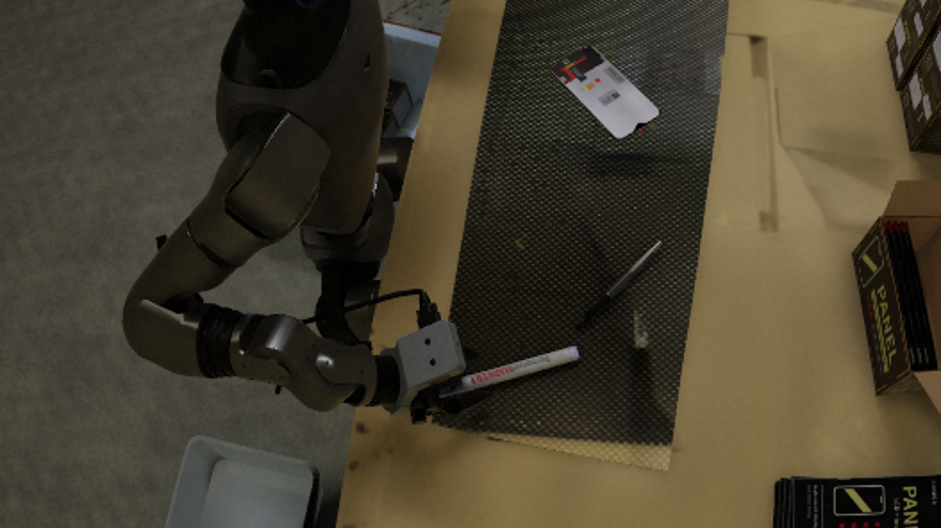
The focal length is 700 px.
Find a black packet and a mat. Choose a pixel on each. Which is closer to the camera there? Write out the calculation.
Black packet: at (884, 511), depth ~ 62.5 cm
Mat: at (600, 206), depth ~ 82.5 cm
Comparison: 62.5 < 82.5
Closer to the camera: black packet
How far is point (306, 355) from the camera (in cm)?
57.6
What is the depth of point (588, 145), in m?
0.86
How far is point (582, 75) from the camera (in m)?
0.91
